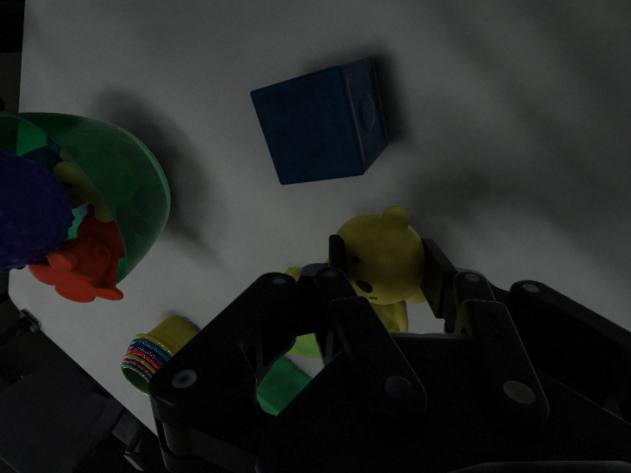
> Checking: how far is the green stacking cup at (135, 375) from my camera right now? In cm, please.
43.3cm
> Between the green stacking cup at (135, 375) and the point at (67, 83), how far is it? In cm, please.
33.7cm
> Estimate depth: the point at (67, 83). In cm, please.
32.0cm
